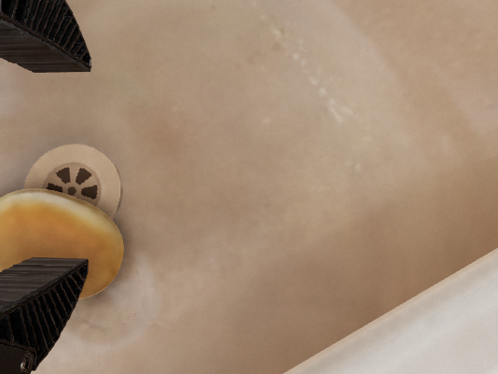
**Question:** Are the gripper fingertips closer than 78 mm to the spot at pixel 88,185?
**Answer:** Yes

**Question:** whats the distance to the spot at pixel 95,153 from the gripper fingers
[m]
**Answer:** Approximately 0.059 m.

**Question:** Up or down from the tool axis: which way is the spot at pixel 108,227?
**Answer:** Down.

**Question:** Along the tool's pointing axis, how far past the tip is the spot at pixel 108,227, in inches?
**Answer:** Approximately 1.6 in.

